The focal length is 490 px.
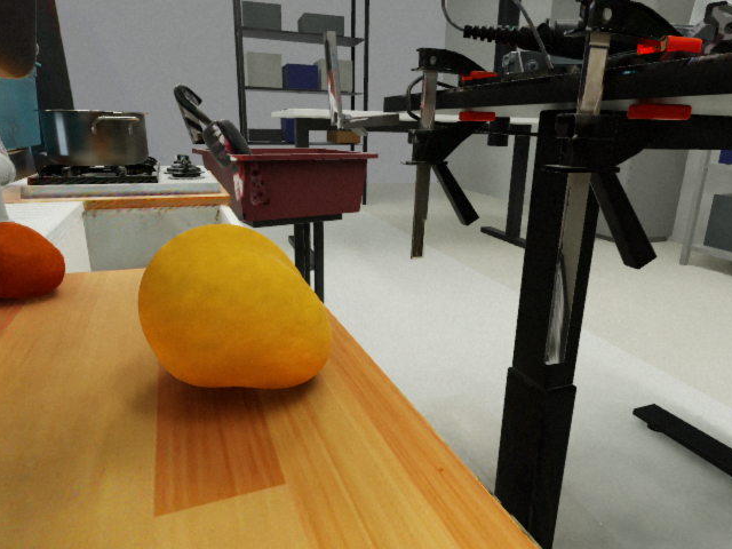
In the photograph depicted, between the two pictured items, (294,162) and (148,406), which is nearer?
(148,406)

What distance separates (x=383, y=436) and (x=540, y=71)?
1.434 ft

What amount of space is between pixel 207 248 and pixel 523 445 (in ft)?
1.83

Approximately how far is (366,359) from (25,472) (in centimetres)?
10.9

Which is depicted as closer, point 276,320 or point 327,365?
point 276,320

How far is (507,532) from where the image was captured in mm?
109

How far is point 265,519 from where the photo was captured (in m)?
0.11

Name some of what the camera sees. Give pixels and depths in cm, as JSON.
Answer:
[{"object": "red crate", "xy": [321, 183], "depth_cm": 127.8}, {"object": "rounded yellow toy", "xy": [193, 291], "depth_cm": 13.7}, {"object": "steel pot", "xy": [71, 138], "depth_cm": 58.7}]

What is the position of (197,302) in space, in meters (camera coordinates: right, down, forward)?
(-0.046, 0.008, 0.135)

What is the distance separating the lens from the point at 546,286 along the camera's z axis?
0.54m

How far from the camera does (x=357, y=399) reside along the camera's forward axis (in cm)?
16.2

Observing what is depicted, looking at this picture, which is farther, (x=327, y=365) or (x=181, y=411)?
(x=327, y=365)

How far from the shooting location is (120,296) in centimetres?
25.6

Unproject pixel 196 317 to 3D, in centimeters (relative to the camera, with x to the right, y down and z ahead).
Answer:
(-4.6, 1.2, 13.5)

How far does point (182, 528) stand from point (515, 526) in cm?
7.5

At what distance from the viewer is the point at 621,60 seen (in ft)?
1.25

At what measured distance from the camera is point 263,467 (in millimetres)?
130

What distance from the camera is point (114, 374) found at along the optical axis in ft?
0.58
